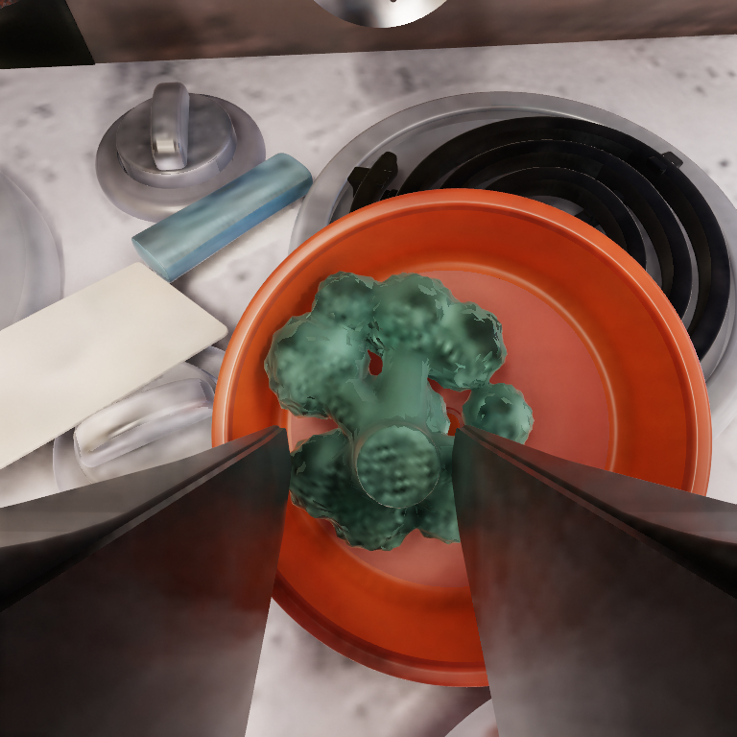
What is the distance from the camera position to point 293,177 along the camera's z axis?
6.88 inches

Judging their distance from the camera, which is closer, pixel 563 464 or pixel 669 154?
pixel 563 464

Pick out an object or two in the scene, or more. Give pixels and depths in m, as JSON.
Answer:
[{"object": "stove knob", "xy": [157, 141], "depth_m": 0.168}, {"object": "cream kitchen utensil", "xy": [44, 396], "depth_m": 0.136}, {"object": "green broccoli", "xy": [385, 428], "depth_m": 0.098}]

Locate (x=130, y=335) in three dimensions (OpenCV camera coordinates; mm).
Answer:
(-60, -8, 146)

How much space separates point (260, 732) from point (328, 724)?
0.01m

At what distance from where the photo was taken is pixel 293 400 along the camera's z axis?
0.372 feet

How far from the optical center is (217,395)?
0.359 feet

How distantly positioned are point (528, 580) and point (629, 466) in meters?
0.07

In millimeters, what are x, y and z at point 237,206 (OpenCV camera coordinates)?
(-38, -47, 167)

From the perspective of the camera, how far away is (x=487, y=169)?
0.544 feet

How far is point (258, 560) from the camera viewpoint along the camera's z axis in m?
0.08

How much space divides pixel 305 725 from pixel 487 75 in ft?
0.69

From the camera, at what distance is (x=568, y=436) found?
128 millimetres

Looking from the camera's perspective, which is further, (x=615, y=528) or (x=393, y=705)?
(x=393, y=705)

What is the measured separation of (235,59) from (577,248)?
16.3 cm

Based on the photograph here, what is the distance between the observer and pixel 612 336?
12.3 centimetres

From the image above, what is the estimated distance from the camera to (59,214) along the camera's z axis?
17.9 cm

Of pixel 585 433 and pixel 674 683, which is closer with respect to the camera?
pixel 674 683
